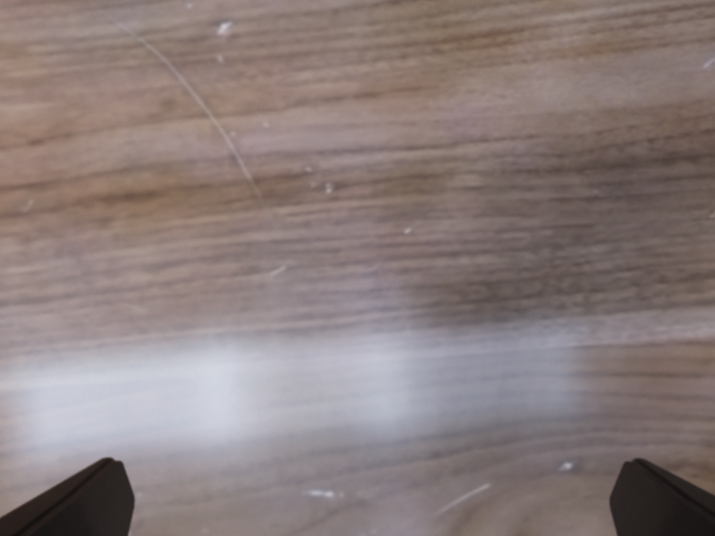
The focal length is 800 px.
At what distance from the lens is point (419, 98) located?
12.03 inches

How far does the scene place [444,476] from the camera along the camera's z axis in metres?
0.301

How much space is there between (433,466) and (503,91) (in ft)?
0.473

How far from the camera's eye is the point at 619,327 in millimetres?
302

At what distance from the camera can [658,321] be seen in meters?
0.302

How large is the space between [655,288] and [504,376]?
0.216ft

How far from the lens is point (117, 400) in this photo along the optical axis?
0.302 meters

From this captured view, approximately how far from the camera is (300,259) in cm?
30.4

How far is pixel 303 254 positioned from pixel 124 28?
111 millimetres

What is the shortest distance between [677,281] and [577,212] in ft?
0.150

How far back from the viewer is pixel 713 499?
0.316 ft

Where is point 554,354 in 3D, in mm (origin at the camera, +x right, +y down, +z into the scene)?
(74, 32, 302)

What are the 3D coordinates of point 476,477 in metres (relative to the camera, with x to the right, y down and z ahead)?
(0.045, 0.078, 0.301)

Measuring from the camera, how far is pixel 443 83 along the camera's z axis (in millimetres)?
306

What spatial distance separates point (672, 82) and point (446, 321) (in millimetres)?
125

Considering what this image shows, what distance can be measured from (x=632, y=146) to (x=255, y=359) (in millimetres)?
164

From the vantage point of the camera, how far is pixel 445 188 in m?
0.304

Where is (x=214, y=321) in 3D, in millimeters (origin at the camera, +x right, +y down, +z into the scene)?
(-54, 20, 303)
